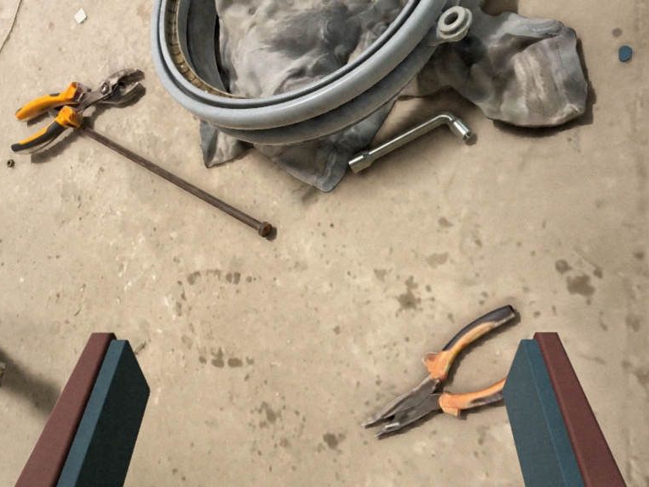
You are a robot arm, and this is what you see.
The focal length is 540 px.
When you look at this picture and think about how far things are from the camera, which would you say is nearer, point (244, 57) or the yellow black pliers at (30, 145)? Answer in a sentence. It looks like point (244, 57) is nearer.
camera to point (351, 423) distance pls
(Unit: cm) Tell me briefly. Somewhere near 51.2 centimeters.
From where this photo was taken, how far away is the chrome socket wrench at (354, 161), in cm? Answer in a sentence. I'd say 52.4 centimeters.
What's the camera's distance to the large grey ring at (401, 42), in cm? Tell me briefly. About 42.5 centimeters from the camera.
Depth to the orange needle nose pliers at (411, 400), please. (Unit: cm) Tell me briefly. Around 48.1 centimeters.
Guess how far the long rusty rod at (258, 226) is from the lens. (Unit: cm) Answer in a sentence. The depth is 56.8 centimeters.
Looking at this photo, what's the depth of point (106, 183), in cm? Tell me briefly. Looks like 69.0 centimeters.
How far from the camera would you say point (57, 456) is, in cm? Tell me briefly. Around 9.0 centimeters.
